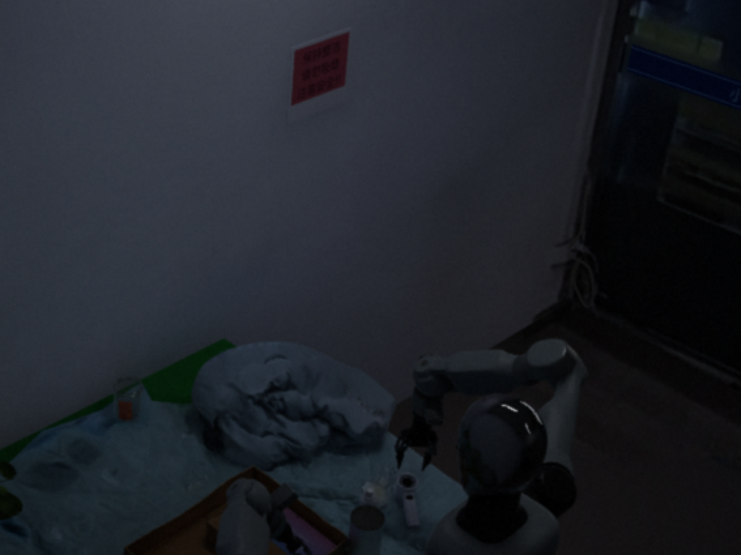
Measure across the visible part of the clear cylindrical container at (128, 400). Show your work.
Actual size ≈ 12.2 cm
Opposite edges: (128, 376), (128, 420)
Size in the image = 420 − 376 = 44 px
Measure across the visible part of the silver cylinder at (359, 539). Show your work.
Actual size ≈ 8.2 cm
Opposite edges: (347, 538), (381, 542)
Size in the image = √((381 − 347)² + (542 − 538)²) = 34 px
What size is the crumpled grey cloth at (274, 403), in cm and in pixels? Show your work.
Actual size ≈ 51.3 cm
Opposite edges: (200, 419), (377, 383)
Size in the image = √((377 − 200)² + (419 − 383)²) = 181 px
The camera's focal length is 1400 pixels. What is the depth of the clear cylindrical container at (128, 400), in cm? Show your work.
Depth = focal length × actual size / size in the image = 1400 × 12.2 / 44 = 388.2 cm
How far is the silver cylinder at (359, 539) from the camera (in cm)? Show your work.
Depth = focal length × actual size / size in the image = 1400 × 8.2 / 34 = 337.6 cm
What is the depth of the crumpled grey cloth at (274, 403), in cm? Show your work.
Depth = focal length × actual size / size in the image = 1400 × 51.3 / 181 = 396.8 cm
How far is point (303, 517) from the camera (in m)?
3.535
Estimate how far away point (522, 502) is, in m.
2.803
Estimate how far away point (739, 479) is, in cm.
500.5
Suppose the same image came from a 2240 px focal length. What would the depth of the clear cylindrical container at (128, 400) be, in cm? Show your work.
Depth = focal length × actual size / size in the image = 2240 × 12.2 / 44 = 621.1 cm
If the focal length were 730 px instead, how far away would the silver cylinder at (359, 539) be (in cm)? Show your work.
Depth = focal length × actual size / size in the image = 730 × 8.2 / 34 = 176.1 cm
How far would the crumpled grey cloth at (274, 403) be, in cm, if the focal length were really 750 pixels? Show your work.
Depth = focal length × actual size / size in the image = 750 × 51.3 / 181 = 212.6 cm
